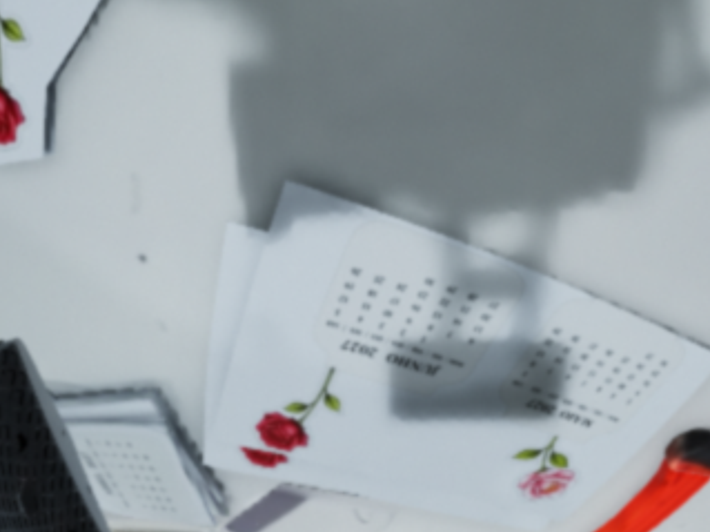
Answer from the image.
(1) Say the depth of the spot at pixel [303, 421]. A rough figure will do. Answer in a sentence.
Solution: Looking through the camera, the spot at pixel [303, 421] is about 10 inches away.
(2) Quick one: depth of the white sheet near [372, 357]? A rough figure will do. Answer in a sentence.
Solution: The camera sees the white sheet near [372, 357] at a depth of 9 inches.
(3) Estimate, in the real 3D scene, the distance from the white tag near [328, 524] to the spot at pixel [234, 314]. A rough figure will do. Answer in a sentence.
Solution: The straight-line distance between the white tag near [328, 524] and the spot at pixel [234, 314] is 6 inches.
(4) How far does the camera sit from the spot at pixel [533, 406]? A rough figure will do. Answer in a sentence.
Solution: The spot at pixel [533, 406] appears at a camera distance of 10 inches.
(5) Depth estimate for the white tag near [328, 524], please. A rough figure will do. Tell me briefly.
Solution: The white tag near [328, 524] sits 13 inches from the camera.
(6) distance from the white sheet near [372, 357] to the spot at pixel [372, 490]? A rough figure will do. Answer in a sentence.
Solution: The real-world distance between the white sheet near [372, 357] and the spot at pixel [372, 490] is approximately 4 inches.
